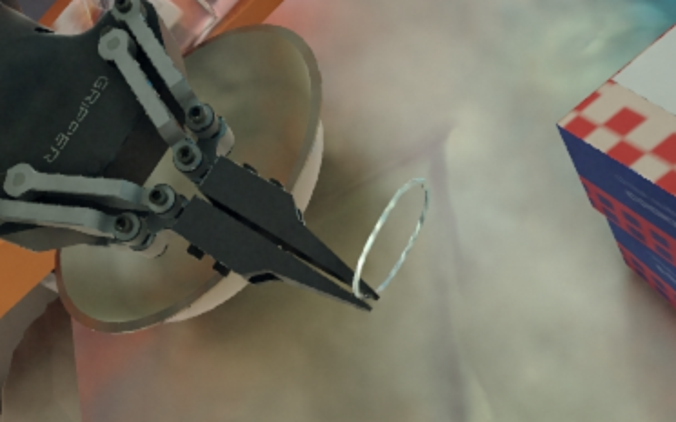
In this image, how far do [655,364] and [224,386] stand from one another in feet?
0.727

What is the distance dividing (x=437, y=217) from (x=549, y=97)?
0.087 m

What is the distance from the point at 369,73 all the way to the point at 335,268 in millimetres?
287

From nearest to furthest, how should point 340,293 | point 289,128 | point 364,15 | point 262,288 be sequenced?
point 340,293, point 262,288, point 289,128, point 364,15

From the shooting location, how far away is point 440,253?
314mm

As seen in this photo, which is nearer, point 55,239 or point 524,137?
point 55,239

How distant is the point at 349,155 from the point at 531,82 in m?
0.115

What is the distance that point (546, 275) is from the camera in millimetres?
280

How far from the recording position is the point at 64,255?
0.411m

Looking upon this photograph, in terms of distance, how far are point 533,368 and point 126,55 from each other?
8.33 inches

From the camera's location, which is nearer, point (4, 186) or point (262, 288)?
point (4, 186)

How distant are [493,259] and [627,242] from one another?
0.233 ft

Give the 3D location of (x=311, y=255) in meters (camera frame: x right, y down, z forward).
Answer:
(-0.008, 0.012, 0.157)

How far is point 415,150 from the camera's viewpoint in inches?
14.17

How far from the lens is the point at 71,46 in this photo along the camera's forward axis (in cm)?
17.8

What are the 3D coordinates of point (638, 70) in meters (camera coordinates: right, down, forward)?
(0.086, -0.041, 0.185)

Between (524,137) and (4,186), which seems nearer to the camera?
(4,186)

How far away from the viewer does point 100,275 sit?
41.6 centimetres

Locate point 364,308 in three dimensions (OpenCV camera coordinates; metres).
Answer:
(0.006, 0.027, 0.156)

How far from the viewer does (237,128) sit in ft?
1.525

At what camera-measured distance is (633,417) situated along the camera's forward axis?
0.235 meters

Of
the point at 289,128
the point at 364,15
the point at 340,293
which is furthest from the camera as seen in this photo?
the point at 364,15

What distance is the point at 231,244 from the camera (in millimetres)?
157
